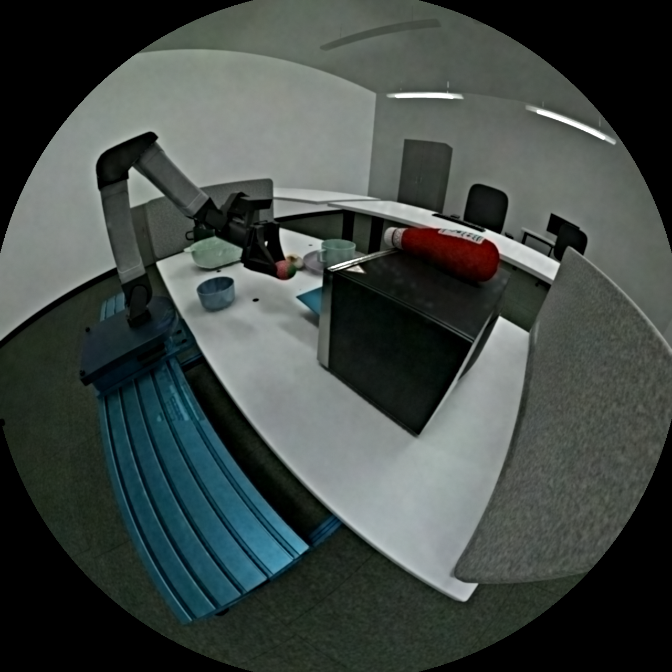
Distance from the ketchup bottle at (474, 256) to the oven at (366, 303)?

A string stretched from the oven at (366, 303) to the ketchup bottle at (474, 256) would measure 182 mm.

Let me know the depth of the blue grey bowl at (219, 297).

The depth of the blue grey bowl at (219, 297) is 579 mm.

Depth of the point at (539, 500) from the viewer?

The distance from the camera to the point at (539, 500) is 136 mm.

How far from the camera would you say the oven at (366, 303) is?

The distance from the camera to the oven at (366, 303) is 305 mm.

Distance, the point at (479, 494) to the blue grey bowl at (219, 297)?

The point at (479, 494) and the blue grey bowl at (219, 297) sit about 706 mm from each other.

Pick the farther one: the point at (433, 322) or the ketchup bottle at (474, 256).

Of the point at (433, 322) and the ketchup bottle at (474, 256), the one farther from the camera is the ketchup bottle at (474, 256).

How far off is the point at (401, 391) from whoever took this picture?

Relative to the camera, the point at (401, 391) sits at a depth of 325 mm.

